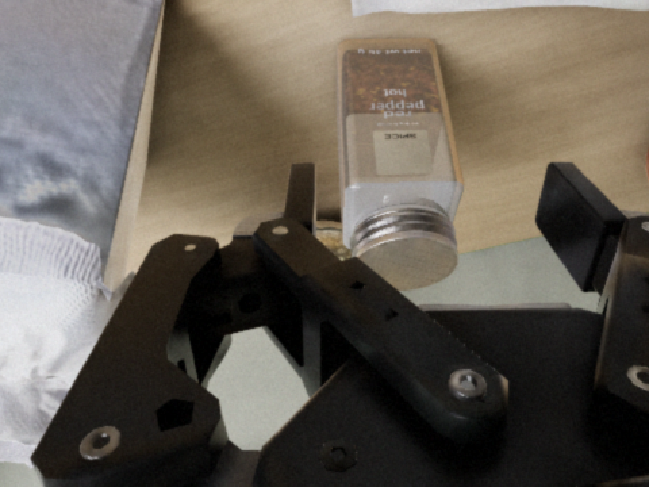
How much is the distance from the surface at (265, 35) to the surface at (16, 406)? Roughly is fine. 17 centimeters
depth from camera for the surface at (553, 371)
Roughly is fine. 8 centimeters
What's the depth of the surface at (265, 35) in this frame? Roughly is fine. 24 centimeters
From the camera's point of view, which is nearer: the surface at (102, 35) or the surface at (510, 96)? the surface at (102, 35)
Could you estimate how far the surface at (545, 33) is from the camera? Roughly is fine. 24 centimeters
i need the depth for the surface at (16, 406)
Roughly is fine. 18 centimeters
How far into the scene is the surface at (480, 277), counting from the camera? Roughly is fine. 39 centimeters
